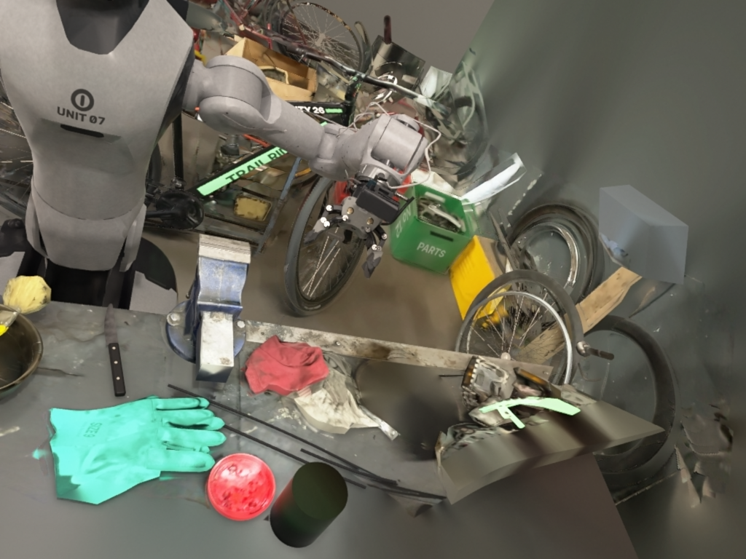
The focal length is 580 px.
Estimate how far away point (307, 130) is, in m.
1.24
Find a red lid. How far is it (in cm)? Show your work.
Location: (248, 493)
Edges: (217, 463), (264, 510)
Span in pixels = √((264 − 217)² + (510 − 463)²) = 66 px
Real span ≈ 10.7 cm
Distance from the camera = focal length × real span ÷ span in pixels = 580 × 10.7 ÷ 66 = 94.0 cm
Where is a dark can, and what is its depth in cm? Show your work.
Location: (312, 484)
Edges: (277, 537), (337, 470)
Span in pixels = √((337 − 277)² + (537 − 470)²) = 90 px
Real span ≈ 14.0 cm
Distance from the camera = focal length × real span ÷ span in pixels = 580 × 14.0 ÷ 90 = 90.2 cm
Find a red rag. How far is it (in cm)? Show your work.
Location: (269, 358)
Edges: (247, 377), (321, 350)
Span in pixels = √((321 − 247)² + (377 − 350)²) = 79 px
Real span ≈ 14.6 cm
Distance from the camera = focal length × real span ÷ span in pixels = 580 × 14.6 ÷ 79 = 107.2 cm
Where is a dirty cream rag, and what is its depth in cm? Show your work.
Location: (334, 413)
Edges: (301, 412), (353, 387)
Span in pixels = √((353 − 301)² + (412 − 387)²) = 58 px
Real span ≈ 10.9 cm
Distance from the camera = focal length × real span ÷ span in pixels = 580 × 10.9 ÷ 58 = 109.0 cm
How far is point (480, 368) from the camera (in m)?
1.34
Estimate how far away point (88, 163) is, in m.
1.12
